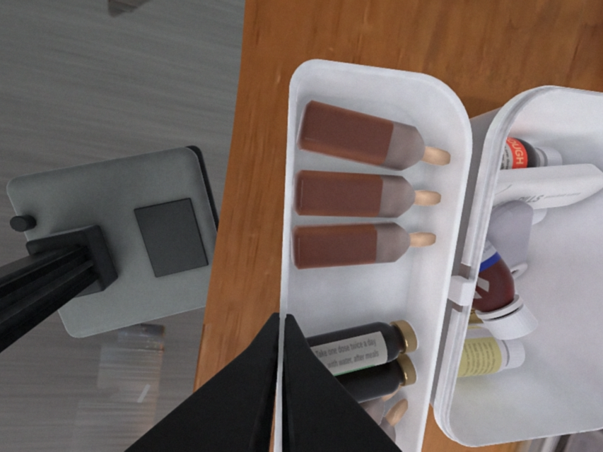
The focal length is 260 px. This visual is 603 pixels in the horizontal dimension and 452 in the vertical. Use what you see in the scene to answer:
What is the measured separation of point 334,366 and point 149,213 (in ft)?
2.335

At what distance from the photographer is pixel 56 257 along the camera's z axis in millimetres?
508

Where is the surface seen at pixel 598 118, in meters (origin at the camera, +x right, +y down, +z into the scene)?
(0.186, -0.068, 0.180)

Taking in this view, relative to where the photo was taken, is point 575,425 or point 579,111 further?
point 575,425

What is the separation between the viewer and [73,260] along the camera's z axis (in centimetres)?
53.2

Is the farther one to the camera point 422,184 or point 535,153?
point 535,153

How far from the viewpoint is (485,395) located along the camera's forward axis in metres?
0.219

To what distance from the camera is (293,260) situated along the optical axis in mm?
109

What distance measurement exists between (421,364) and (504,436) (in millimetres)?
124

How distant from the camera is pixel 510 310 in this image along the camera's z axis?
0.648 ft

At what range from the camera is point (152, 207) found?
678mm

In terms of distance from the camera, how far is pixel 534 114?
0.175 m

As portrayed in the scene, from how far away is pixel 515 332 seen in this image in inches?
7.75

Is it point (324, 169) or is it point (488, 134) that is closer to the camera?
point (324, 169)

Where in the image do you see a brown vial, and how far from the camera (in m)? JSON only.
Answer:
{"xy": [345, 186], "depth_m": 0.101}

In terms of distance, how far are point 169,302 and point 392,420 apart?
0.755 m

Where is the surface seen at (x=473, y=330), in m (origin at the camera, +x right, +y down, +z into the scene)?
(0.145, 0.089, 0.235)

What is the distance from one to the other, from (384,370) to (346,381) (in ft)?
0.062

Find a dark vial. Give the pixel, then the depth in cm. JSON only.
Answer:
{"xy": [350, 344], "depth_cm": 11.5}
